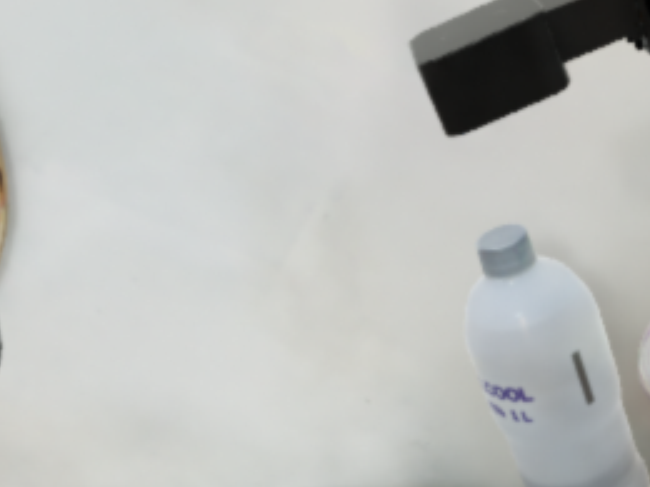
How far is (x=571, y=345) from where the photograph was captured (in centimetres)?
57.9

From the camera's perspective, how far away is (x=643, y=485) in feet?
2.096

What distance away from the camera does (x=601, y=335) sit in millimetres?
598

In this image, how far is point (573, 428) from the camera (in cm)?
59.8

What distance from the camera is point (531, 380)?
586mm

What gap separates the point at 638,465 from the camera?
0.642 m

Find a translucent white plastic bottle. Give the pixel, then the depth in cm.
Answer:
(551,418), 59.5 cm

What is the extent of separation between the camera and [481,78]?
34.2 cm
